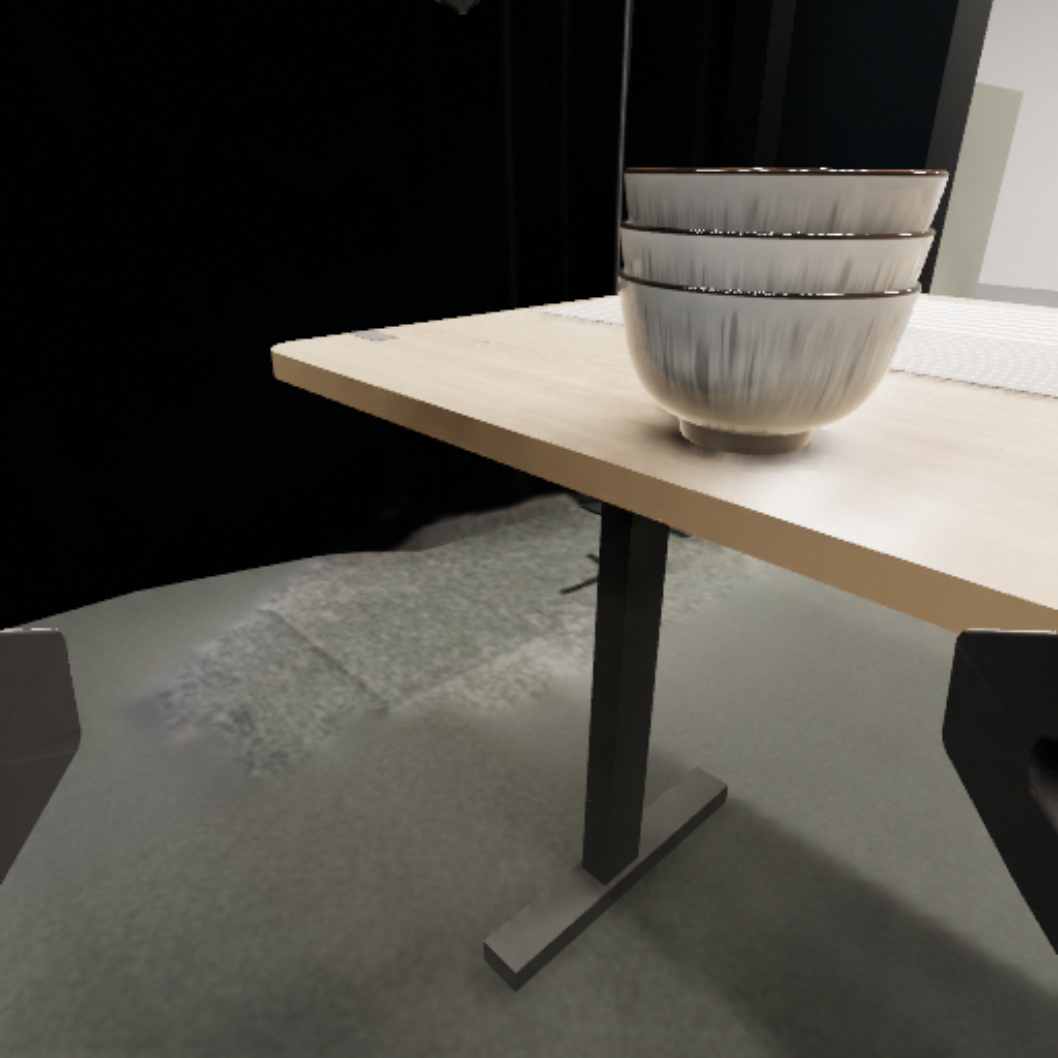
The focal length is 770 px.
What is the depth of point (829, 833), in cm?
100.0
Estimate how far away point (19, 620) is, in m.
1.43
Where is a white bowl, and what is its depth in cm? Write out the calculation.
Position in the image: (709, 199)
Opposite edges: (626, 198), (937, 202)
Span in pixels = sqrt((937 - 626)^2 + (202 - 198)^2) = 311 px
Actual span: about 10.5 cm
Depth = focal length * actual span / span in pixels = 770 * 10.5 / 311 = 26.0 cm
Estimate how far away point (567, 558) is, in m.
1.71
